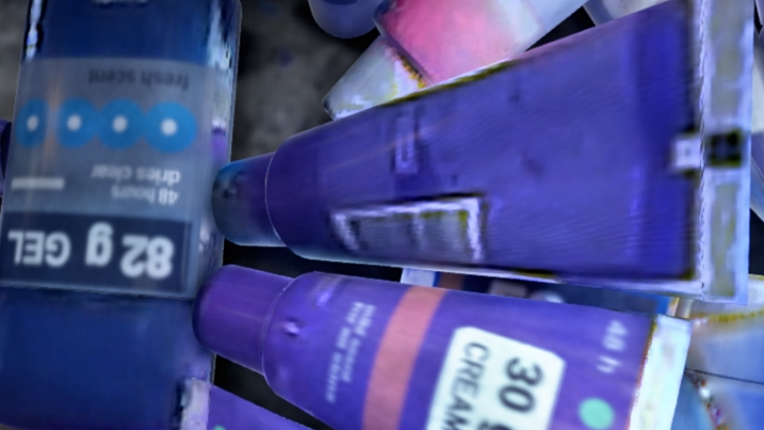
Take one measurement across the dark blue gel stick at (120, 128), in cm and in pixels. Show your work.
Physical size ~ 5.7 cm
Opposite edges: (12, 120), (232, 137)
Size in the image = sqrt((232 - 12)**2 + (137 - 120)**2) = 221 px
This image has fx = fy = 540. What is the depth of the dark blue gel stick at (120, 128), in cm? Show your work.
Depth = focal length * physical size / size in the image = 540 * 5.7 / 221 = 13.9 cm
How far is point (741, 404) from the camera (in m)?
0.109
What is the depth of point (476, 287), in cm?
11.9
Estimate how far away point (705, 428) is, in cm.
11.1
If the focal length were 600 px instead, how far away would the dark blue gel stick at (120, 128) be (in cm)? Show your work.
Depth = focal length * physical size / size in the image = 600 * 5.7 / 221 = 15.5 cm
